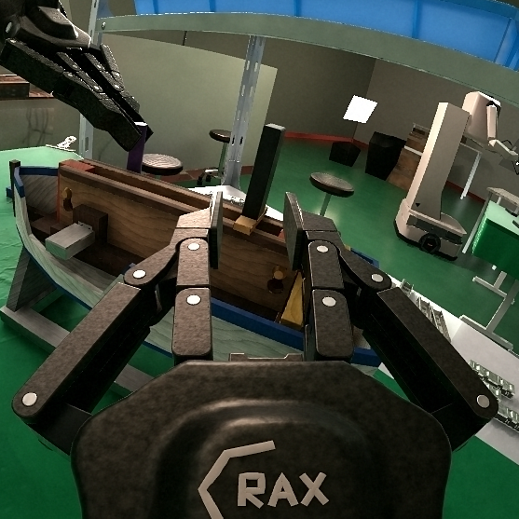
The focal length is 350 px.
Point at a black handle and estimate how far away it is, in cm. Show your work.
Pixel: (260, 174)
Edge pixels: (245, 233), (278, 125)
Size in the image = √((278 - 245)² + (233 - 125)²) = 113 px
Actual size ≈ 6.0 cm
Depth = focal length · actual size / size in the image = 350 · 6.0 / 113 = 18.6 cm
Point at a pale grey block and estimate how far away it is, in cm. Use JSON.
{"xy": [61, 242], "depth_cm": 20.3}
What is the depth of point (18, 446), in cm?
17.4
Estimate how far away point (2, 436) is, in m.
0.176
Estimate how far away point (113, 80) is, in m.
0.250
